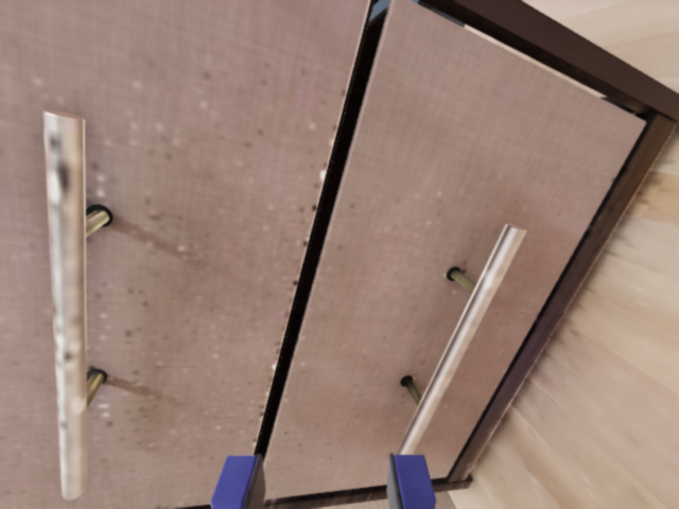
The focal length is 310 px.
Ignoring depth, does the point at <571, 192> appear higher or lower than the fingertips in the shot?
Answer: higher
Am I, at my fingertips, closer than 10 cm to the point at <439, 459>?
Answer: no
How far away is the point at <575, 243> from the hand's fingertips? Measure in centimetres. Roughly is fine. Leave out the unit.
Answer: 25
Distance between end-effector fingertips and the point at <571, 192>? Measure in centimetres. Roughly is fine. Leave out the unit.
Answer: 23
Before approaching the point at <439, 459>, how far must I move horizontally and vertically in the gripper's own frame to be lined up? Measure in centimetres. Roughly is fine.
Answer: right by 11 / down by 19
